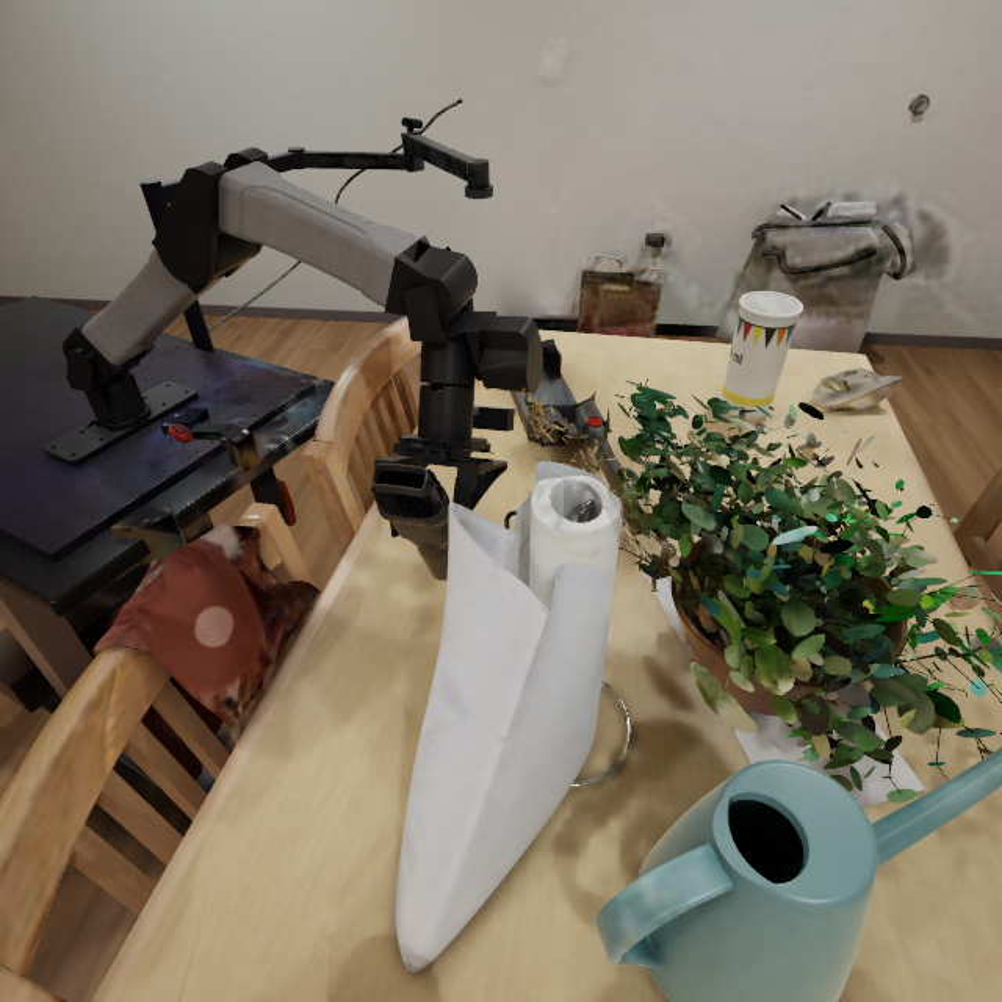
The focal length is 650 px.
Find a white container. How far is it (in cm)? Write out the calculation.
Location: (749, 373)
Endpoints: (731, 345), (784, 362)
Size in the image = √((784 − 731)² + (362 − 345)²) = 56 px
Real size ≈ 8.1 cm
Distance = focal length × real size / size in the image = 650 × 8.1 / 56 = 94.0 cm
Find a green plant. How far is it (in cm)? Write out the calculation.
Location: (833, 630)
Endpoints: (629, 410), (923, 734)
Size in the image = √((923 − 629)² + (734 − 410)²) = 438 px
Real size ≈ 36.7 cm
Distance = focal length × real size / size in the image = 650 × 36.7 / 438 = 54.5 cm
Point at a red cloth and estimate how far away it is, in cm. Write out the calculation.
Location: (255, 612)
Endpoints: (147, 571), (281, 662)
Size in the image = √((281 − 147)² + (662 − 571)²) = 162 px
Real size ≈ 16.3 cm
Distance = focal length × real size / size in the image = 650 × 16.3 / 162 = 65.4 cm
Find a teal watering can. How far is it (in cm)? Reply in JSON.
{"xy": [735, 872], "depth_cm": 37.3}
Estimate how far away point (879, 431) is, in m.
1.00
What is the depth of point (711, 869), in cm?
38.2
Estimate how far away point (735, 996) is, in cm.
40.7
